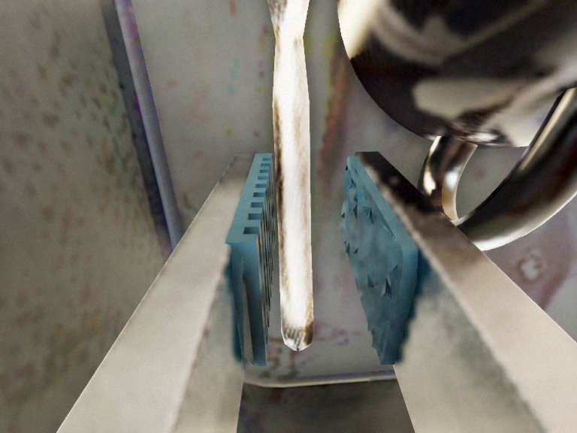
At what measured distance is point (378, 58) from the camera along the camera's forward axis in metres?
0.068

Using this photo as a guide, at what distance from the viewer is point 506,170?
0.299 feet

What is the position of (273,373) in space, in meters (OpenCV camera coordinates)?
(-0.006, 0.056, 0.110)

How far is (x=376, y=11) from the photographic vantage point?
59 mm

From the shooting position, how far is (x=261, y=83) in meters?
0.085

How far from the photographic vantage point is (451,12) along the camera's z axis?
4.4 cm

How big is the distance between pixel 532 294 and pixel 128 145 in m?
0.133

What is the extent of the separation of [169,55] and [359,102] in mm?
54

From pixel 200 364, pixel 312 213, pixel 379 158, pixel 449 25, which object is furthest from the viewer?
pixel 312 213

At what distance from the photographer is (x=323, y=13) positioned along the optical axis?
8.1cm

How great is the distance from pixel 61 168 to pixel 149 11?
5.1 cm

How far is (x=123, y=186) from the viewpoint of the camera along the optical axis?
76mm

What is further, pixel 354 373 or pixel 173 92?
pixel 354 373

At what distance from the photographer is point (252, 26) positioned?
0.268ft

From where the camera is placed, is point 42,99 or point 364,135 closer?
point 42,99

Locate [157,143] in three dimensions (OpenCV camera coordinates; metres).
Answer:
(-0.038, -0.021, 0.089)

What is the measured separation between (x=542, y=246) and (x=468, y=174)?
35 mm
